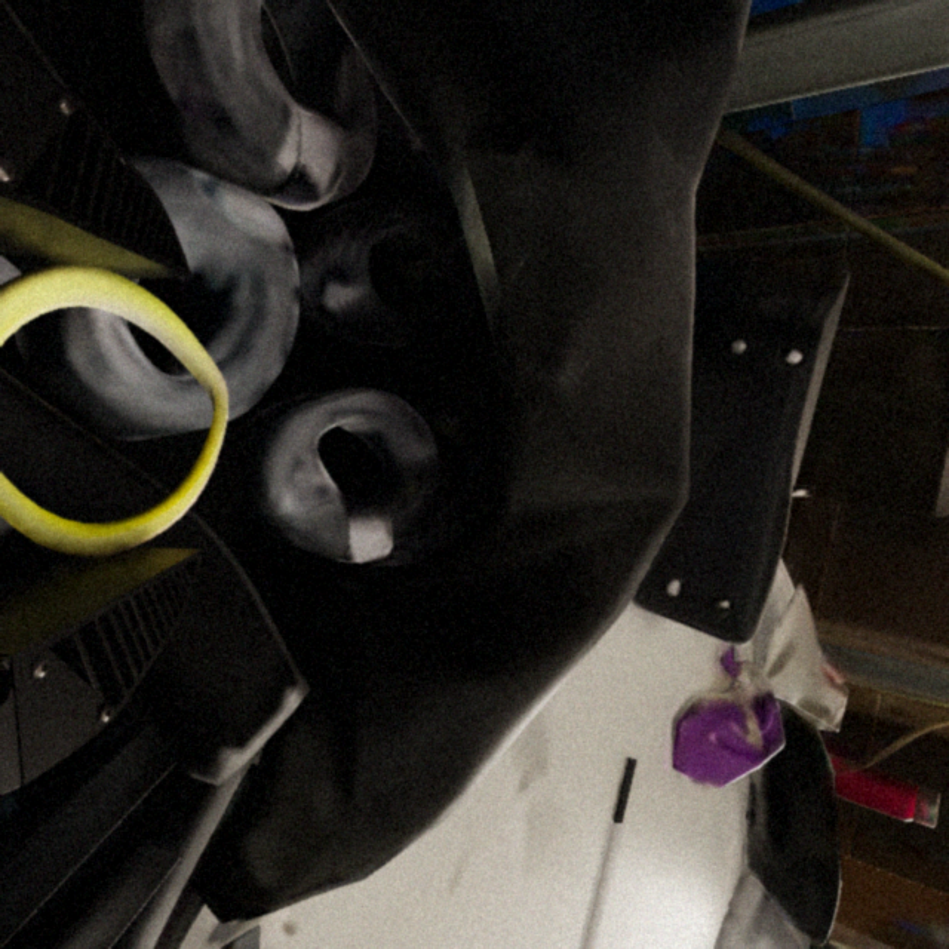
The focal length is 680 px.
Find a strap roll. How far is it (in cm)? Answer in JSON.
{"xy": [361, 528], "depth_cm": 32.4}
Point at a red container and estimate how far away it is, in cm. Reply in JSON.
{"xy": [871, 792], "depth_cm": 111.2}
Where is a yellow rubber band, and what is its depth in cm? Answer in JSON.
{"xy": [123, 295], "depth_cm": 15.5}
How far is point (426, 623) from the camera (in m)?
0.288
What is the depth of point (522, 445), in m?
0.276
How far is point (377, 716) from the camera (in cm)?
27.6
